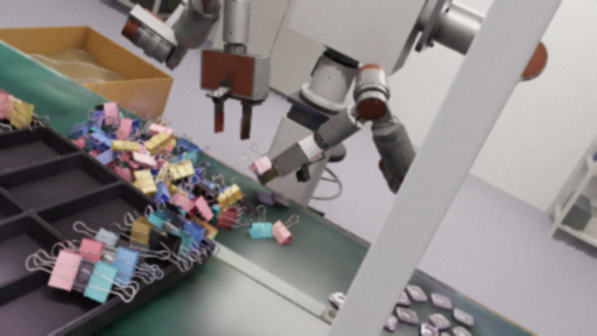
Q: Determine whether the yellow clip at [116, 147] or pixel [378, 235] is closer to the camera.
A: pixel [378, 235]
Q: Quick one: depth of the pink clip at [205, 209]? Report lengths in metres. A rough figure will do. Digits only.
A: 1.23
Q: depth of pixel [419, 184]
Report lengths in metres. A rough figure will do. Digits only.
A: 0.48
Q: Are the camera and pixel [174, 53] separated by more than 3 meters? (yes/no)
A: No.
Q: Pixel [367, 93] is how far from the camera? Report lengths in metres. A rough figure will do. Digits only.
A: 1.15
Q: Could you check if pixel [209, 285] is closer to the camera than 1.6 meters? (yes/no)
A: Yes.
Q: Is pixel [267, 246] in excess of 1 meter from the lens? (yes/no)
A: Yes.
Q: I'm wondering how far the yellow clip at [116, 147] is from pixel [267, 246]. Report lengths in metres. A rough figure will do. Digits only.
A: 0.37
